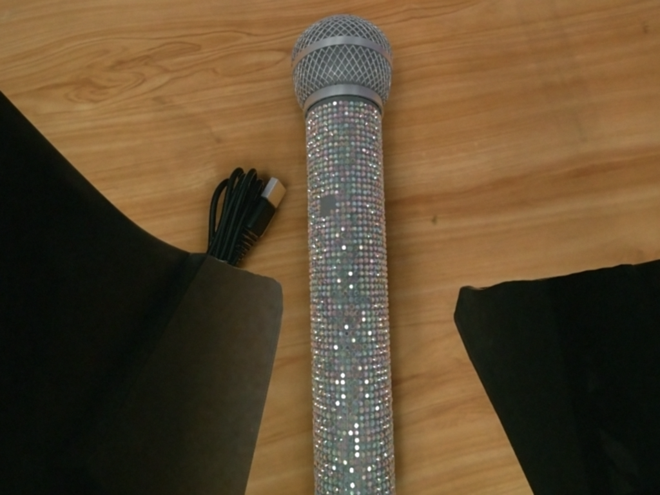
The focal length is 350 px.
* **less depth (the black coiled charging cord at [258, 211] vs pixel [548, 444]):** Pixel [548, 444]
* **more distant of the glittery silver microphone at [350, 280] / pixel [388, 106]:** Pixel [388, 106]
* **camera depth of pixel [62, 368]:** 1.0 inches
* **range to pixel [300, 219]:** 7.6 inches
